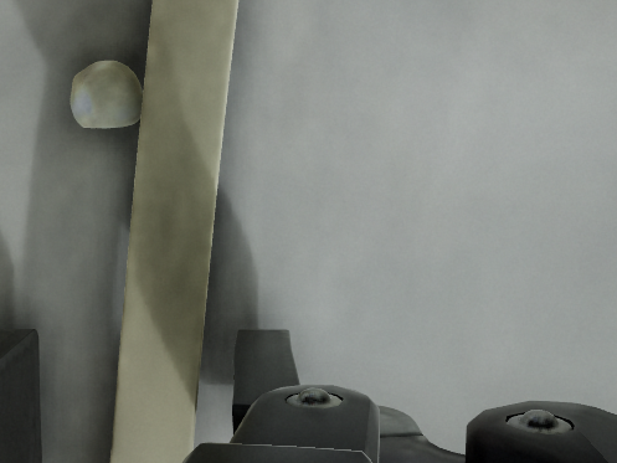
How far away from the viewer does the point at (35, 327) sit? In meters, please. about 0.121 m
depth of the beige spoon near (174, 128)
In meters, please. about 0.110 m
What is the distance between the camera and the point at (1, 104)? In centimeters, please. about 11.8 cm
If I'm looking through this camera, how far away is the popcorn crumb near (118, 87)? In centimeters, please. about 11.0 cm
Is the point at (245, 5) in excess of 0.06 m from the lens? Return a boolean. true
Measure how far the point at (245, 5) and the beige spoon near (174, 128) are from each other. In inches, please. about 0.9 in
